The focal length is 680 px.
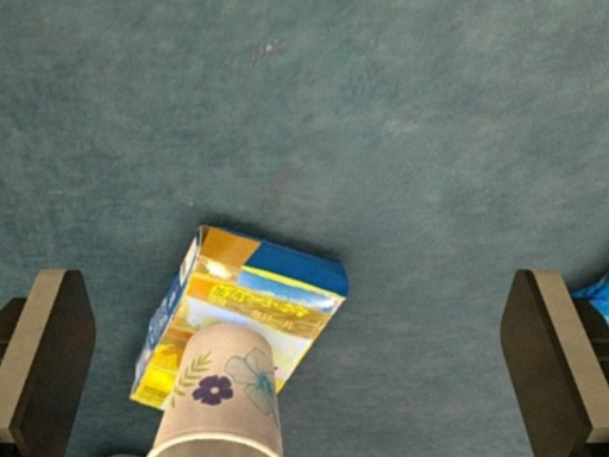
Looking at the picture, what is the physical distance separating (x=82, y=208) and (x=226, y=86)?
11.4 centimetres

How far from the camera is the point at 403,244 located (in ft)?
1.304

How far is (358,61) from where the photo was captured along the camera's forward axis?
1.058ft

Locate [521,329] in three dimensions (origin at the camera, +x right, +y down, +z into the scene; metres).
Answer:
(0.042, 0.019, 0.131)

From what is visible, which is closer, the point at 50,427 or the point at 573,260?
the point at 50,427

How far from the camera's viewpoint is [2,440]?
104 mm

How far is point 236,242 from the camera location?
373 mm

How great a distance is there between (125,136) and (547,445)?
0.279 metres

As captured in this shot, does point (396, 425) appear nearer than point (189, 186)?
No

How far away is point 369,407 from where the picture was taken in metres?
0.501

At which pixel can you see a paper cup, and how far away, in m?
(215,420), 0.334 m

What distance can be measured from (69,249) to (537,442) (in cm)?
32.9

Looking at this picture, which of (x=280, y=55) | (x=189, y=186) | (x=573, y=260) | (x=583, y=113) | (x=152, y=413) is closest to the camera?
(x=280, y=55)

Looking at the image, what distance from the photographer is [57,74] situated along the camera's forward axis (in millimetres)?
325

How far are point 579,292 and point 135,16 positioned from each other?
0.294 m

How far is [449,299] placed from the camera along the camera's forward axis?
428mm

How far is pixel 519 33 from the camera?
31.5 cm

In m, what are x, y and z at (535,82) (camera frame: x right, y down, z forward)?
(0.112, -0.070, 0.331)
